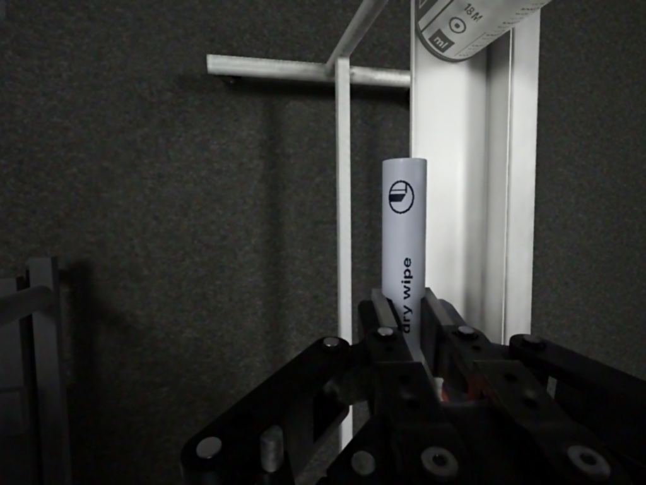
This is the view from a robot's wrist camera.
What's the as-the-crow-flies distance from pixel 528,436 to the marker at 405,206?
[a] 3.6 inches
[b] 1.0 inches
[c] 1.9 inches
a
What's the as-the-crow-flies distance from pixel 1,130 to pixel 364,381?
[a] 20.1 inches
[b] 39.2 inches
b
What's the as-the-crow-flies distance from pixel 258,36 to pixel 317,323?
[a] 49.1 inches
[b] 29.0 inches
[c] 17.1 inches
b
